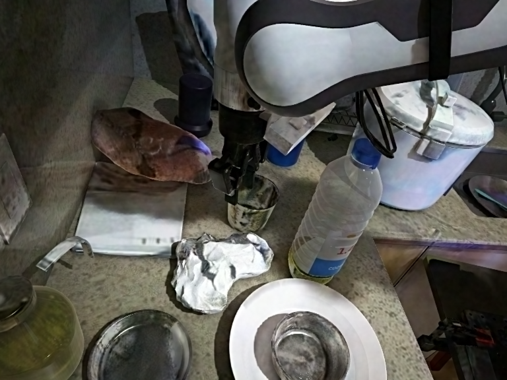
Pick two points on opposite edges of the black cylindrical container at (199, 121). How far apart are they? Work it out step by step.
True span ~ 8.3 cm
Edge pixels: (178, 105), (211, 105)
Span in the image = 211 - 178 = 33 px
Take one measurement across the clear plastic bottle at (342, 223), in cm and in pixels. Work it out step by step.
True span ~ 9.1 cm
Edge pixels: (307, 209), (362, 232)
Span in the image = sqrt((362 - 307)**2 + (232 - 209)**2) = 60 px
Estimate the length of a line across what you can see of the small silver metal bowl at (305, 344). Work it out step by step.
True span ~ 11.4 cm
Edge pixels: (271, 345), (347, 345)
Span in the image = 347 - 271 = 76 px
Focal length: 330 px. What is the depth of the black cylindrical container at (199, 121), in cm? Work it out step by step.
Depth = focal length * true span / span in the image = 330 * 8.3 / 33 = 83.0 cm
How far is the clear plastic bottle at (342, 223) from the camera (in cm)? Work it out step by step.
Depth = focal length * true span / span in the image = 330 * 9.1 / 60 = 50.0 cm
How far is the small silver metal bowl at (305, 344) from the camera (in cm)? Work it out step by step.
Depth = focal length * true span / span in the image = 330 * 11.4 / 76 = 49.5 cm
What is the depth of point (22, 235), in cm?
43.1
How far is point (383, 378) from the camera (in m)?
0.47
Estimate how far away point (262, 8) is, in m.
0.25
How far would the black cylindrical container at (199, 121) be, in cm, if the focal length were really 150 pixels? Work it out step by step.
Depth = focal length * true span / span in the image = 150 * 8.3 / 33 = 37.7 cm
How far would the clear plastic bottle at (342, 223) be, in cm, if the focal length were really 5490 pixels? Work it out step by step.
Depth = focal length * true span / span in the image = 5490 * 9.1 / 60 = 832.6 cm
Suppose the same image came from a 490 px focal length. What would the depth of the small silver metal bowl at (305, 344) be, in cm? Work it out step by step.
Depth = focal length * true span / span in the image = 490 * 11.4 / 76 = 73.5 cm
